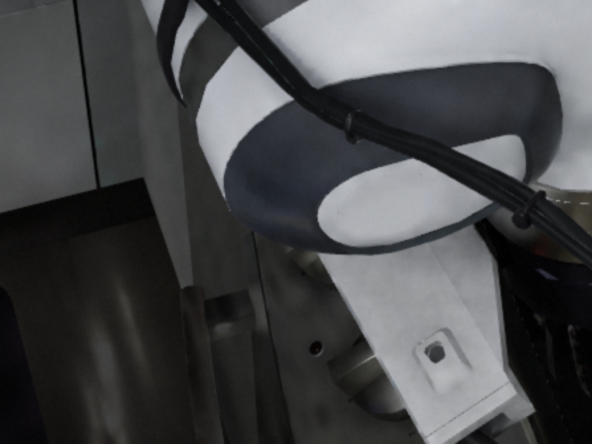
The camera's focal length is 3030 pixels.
| closest to lens, the spot at column 485, row 0 or the spot at column 45, row 341 | The spot at column 485, row 0 |
| the spot at column 530, row 231 camera depth | 1.1 m |
| distance from camera to the spot at column 106, row 24 | 2.3 m |
| greater camera distance (the spot at column 415, row 92, the spot at column 152, row 139) | The spot at column 152, row 139 |
| the spot at column 12, row 288 depth estimate | 2.6 m |
| distance between the spot at column 45, row 341 and the spot at column 415, row 92 | 1.7 m |
